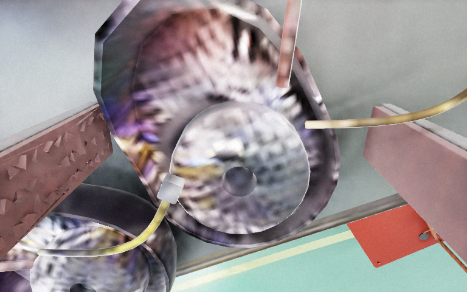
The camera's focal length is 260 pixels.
### Relative to the gripper's current aim, how far over and up or down is the surface at (317, 55)?
[A] left: 1.2 inches / down: 1.0 inches
[B] left: 1.2 inches / up: 1.0 inches
[C] right: 1.2 inches / up: 1.0 inches
[D] right: 1.2 inches / down: 1.0 inches
C

### Right or left: which way to slide the gripper toward the surface at (4, 86)?
[A] left
[B] right
A

### For the next grasp on the surface at (278, 5), shift left or shift right?
[A] left
[B] right
B

### To line the tool tip up with the surface at (278, 5), do you move up or down in the image?
[A] up
[B] down
A

### What's the z-distance of the surface at (278, 5) from the camera?
[A] 3.8 inches
[B] 2.6 inches
[C] 5.6 inches
[D] 8.4 inches
A

### How far in front of the tool tip does the surface at (4, 86) sit along the tool axis, ignoring sideways offset, in inches?
0.8 inches

### In the tool frame, what's the up-or-down component of the offset to the surface at (4, 86) from the tool axis, in inches?
up: 0.5 inches

### Looking at this photo, what's the depth of the surface at (317, 55)?
[A] 8.7 inches
[B] 18.5 inches
[C] 4.1 inches
[D] 39.5 inches
C

